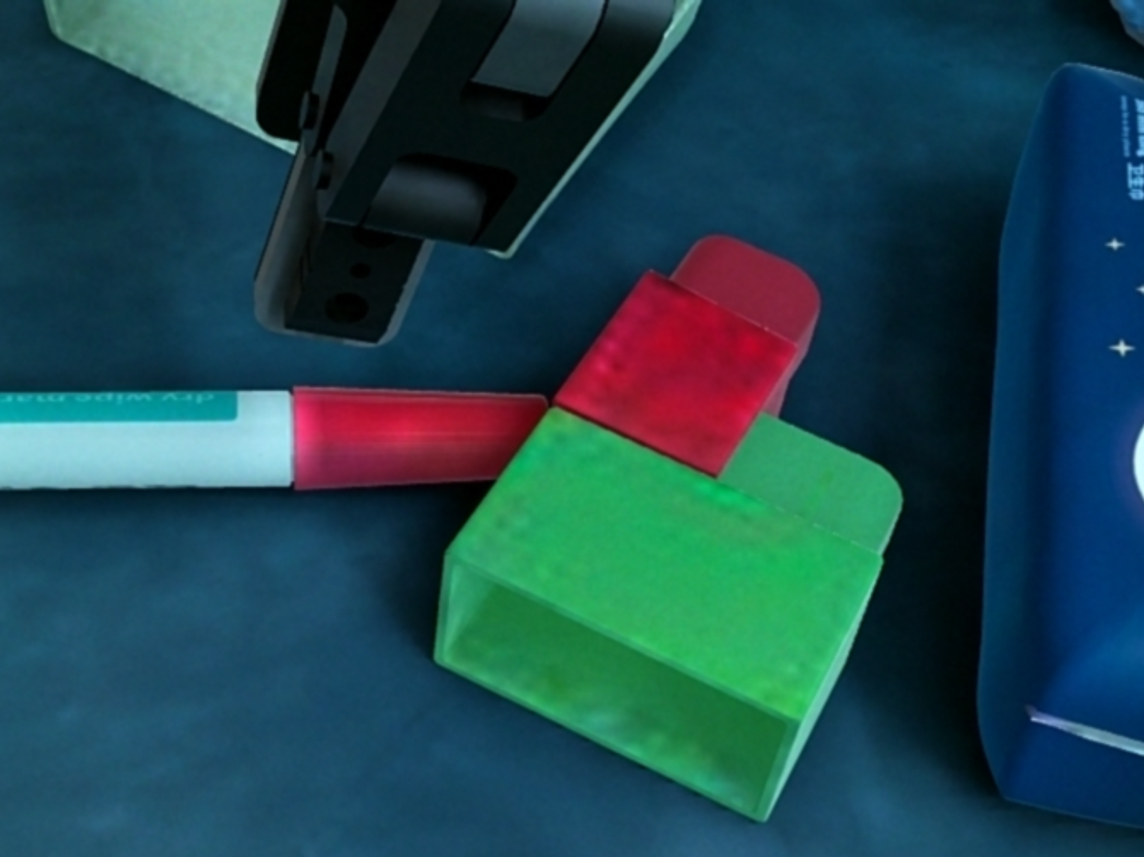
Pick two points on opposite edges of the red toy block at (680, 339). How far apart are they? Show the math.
Real span ≈ 3.3 cm
Edges: (618, 311), (786, 386)
Span in the image = √((786 − 618)² + (386 − 311)²) = 184 px
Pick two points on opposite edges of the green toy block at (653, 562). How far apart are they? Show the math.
Real span ≈ 6.3 cm
Edges: (495, 484), (846, 657)
Span in the image = √((846 − 495)² + (657 − 484)²) = 391 px
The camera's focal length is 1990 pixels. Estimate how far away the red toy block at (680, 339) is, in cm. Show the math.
Depth = focal length × real span ÷ span in the image = 1990 × 3.3 ÷ 184 = 35.7 cm
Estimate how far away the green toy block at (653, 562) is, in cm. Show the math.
Depth = focal length × real span ÷ span in the image = 1990 × 6.3 ÷ 391 = 32.1 cm
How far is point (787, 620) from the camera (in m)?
0.315
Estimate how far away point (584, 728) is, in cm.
33.3
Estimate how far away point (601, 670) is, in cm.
34.1
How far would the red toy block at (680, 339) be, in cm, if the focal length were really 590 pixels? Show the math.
Depth = focal length × real span ÷ span in the image = 590 × 3.3 ÷ 184 = 10.6 cm
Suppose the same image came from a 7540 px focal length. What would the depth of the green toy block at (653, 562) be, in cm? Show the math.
Depth = focal length × real span ÷ span in the image = 7540 × 6.3 ÷ 391 = 121.5 cm
